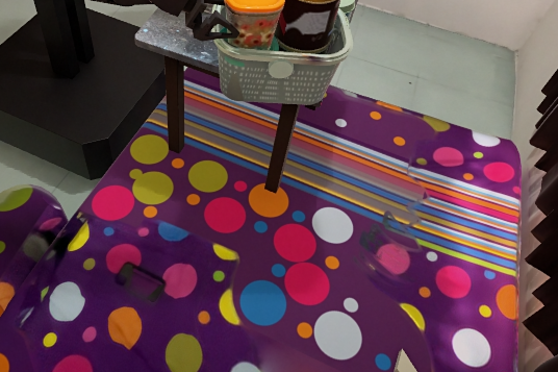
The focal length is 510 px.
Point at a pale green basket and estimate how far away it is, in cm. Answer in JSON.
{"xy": [302, 82], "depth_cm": 110.0}
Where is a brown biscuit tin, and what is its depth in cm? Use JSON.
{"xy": [311, 28], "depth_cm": 104.2}
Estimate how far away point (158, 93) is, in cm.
194.8
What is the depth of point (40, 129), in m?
1.703
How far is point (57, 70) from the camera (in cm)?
183.2
